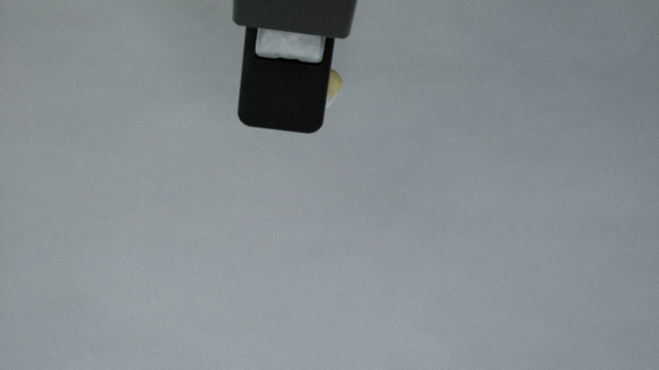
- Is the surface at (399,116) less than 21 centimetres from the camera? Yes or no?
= No.
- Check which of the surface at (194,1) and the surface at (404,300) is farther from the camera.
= surface at (194,1)
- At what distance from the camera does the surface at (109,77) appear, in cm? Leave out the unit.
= 47.9
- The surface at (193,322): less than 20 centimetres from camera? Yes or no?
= No.
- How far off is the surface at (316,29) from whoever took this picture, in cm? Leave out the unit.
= 34.0
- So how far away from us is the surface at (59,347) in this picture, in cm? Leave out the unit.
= 38.4
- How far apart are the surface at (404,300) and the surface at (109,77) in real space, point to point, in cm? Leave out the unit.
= 12.9
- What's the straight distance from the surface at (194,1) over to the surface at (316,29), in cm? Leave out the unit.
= 18.9
